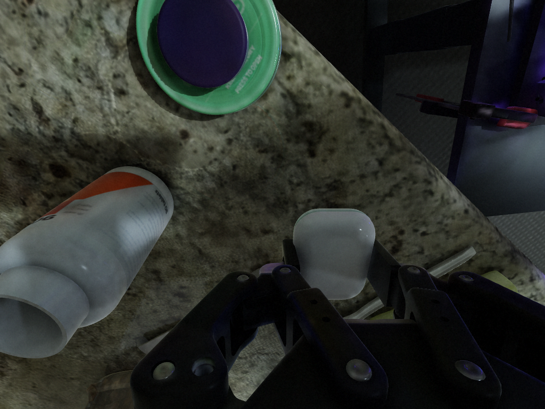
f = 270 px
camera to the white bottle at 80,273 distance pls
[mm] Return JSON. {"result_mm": 104}
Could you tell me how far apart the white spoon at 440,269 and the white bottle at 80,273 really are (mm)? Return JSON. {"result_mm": 243}
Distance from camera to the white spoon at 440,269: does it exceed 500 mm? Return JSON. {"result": false}
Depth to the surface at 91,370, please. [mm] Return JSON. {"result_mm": 276}
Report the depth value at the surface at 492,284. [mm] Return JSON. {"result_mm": 104}
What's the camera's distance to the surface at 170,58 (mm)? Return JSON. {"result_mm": 121}
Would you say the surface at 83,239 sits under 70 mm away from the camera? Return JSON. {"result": false}
